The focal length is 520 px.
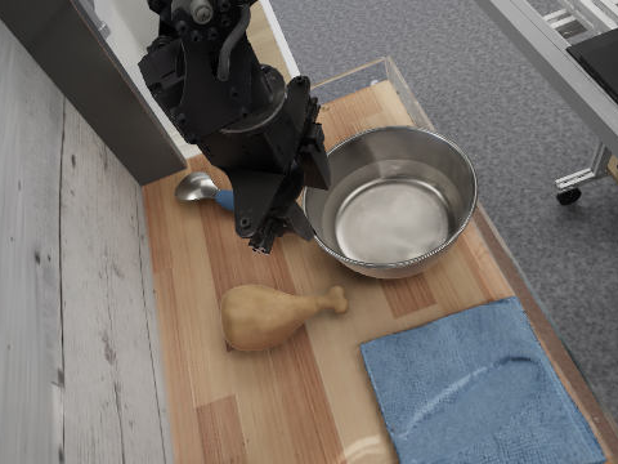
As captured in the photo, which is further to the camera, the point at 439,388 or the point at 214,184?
the point at 214,184

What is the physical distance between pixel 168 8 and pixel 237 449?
273 mm

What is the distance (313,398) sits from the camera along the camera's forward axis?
34.6 centimetres

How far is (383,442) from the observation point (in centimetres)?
32.2

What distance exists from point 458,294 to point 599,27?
29.4cm

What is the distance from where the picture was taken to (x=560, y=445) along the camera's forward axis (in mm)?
292

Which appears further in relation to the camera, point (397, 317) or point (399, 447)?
point (397, 317)

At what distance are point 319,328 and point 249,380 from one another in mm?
61

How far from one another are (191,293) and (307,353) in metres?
0.111

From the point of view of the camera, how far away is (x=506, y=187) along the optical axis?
108.9 centimetres

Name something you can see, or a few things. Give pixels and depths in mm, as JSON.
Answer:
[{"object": "drumstick", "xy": [256, 309], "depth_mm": 348}, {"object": "spoon", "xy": [191, 184], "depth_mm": 455}, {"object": "metal bowl", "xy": [413, 204], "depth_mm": 406}]

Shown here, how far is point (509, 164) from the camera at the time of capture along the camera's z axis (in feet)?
3.664

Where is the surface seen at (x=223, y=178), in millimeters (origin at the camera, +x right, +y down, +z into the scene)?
(-77, -48, 469)

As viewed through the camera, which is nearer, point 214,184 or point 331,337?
point 331,337

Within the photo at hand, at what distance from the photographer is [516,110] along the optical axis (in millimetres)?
1187

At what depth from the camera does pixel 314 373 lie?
1.164 feet

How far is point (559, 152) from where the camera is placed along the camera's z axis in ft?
3.618

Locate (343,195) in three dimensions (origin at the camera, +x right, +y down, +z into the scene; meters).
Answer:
(0.027, -0.029, 0.419)
